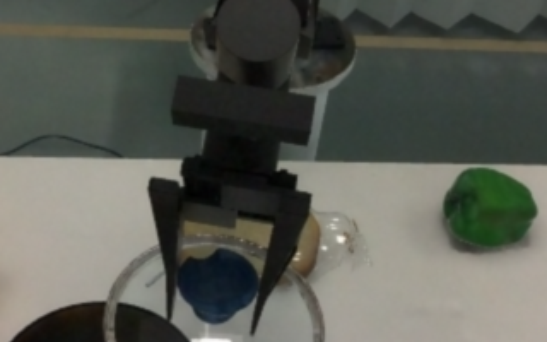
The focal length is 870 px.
Between point <151, 33> and point <479, 310>, the greater distance from the camera belongs to point <151, 33>.
Looking through the camera, the green bell pepper @ <501, 204> is about 0.94 metres away.
Point <38, 48> sits 2.40 metres from the camera.
The camera is separated from point <152, 82> by 2.35 metres.
For point <438, 236> versus point <21, 86>, closer to the camera is point <438, 236>.
